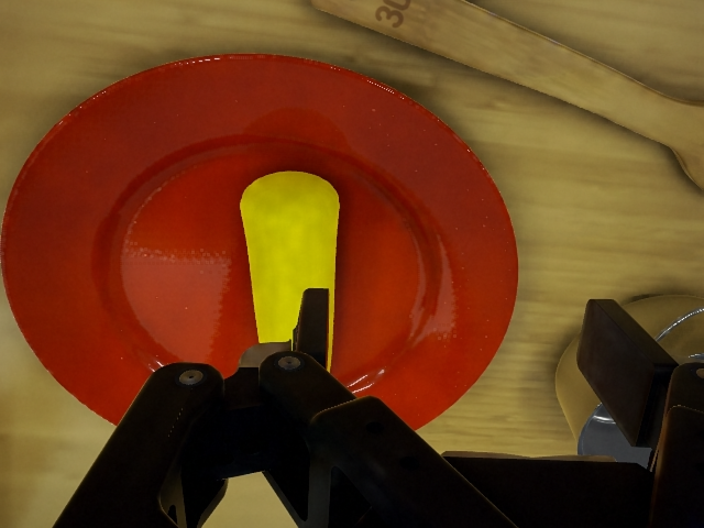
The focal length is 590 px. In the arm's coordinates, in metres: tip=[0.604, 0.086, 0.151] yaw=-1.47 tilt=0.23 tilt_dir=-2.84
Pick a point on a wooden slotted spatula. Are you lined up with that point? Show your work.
Wooden slotted spatula: at (531, 50)
Where the gripper would land: (405, 150)
Gap right in the image ≈ 0.051 m
Gap up in the image ≈ 0.043 m
Image right, in the arm's axes = (cos(yaw), sin(yaw)) = (cos(-1.47), sin(-1.47)) = (0.101, -0.995)
Image up, in the arm's axes = (-sin(yaw), cos(yaw)) = (0.995, 0.101)
Move = gap right × image right + gap up × image up = 0.051 × (0.101, -0.995) + 0.043 × (0.995, 0.101) = (0.048, -0.046) m
New position = tip + move = (0.604, 0.086) + (0.048, -0.046) = (0.652, 0.040) m
Length of the move = √(0.048² + (-0.046)²) = 0.066 m
Lined up (within 0.02 m)? 0.066 ≥ 0.02, so no
